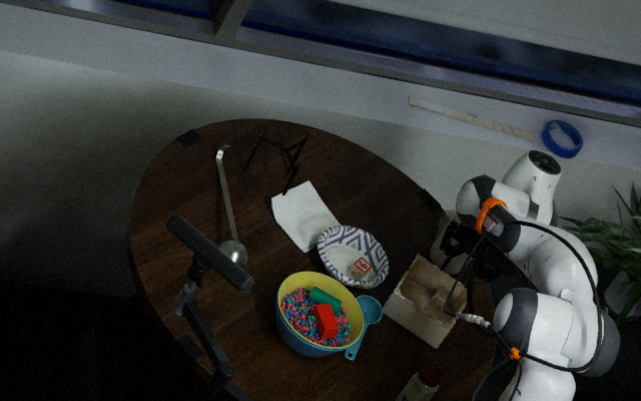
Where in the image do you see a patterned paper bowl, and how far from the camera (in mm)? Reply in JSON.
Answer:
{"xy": [338, 251], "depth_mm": 4619}

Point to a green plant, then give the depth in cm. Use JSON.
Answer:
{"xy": [628, 306], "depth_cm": 523.4}

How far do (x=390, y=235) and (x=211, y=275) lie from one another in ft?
1.456

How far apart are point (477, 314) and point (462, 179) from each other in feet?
2.637

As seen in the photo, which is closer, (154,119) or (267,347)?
(267,347)

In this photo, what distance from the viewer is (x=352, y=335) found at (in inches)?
173.82

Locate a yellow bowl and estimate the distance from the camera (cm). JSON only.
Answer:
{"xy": [323, 282], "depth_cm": 445.7}

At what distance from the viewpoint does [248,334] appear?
172.48 inches

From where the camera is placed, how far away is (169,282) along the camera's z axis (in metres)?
4.382

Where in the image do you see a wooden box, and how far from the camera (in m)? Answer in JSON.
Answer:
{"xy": [413, 295], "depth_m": 4.622}

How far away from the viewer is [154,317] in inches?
170.53

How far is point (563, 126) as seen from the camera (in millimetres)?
5448

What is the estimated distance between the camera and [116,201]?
5.306 m

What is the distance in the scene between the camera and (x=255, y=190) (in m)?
4.633

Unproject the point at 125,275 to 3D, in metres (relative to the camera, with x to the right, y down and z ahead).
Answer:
(-0.454, 0.174, 5.516)

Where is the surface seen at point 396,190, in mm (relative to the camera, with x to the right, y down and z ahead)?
(153, -19, 4803)

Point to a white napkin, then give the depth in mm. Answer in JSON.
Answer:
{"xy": [296, 222], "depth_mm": 4615}

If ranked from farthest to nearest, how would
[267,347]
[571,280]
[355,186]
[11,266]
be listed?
[11,266], [355,186], [267,347], [571,280]

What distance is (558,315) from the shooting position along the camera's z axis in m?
3.918

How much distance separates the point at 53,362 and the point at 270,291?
3.972ft

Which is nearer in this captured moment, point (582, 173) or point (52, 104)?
point (52, 104)

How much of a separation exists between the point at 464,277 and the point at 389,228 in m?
0.179
